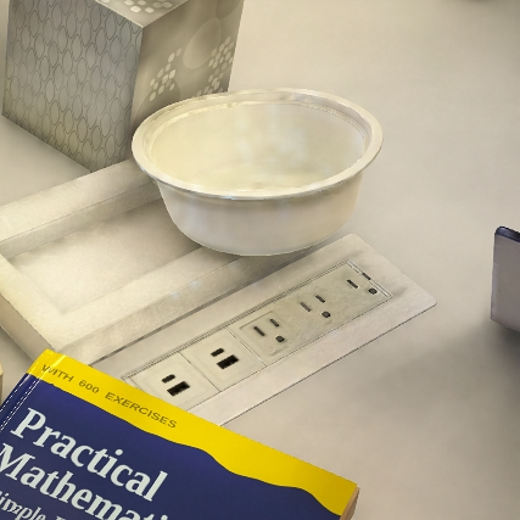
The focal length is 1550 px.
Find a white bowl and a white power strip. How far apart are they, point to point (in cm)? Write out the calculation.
White bowl: at (283, 172), depth ≈ 100.9 cm
White power strip: at (340, 292), depth ≈ 96.4 cm
Difference across the image ≈ 8.3 cm
Depth difference = 100.9 - 96.4 = 4.5 cm
Distance = sqrt(difference across the image^2 + depth difference^2) = sqrt(8.3^2 + 4.5^2) = 9.4 cm
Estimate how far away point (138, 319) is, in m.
0.910
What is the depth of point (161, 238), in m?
0.975
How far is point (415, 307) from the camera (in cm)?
95.8
